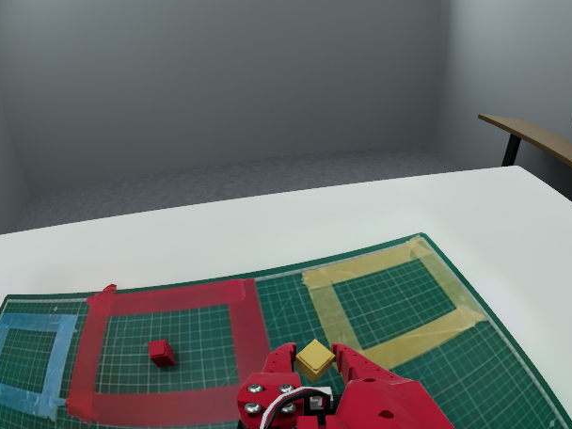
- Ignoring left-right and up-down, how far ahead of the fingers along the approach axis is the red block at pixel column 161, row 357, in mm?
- 23 mm
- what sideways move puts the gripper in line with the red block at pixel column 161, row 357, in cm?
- left by 11.3 cm
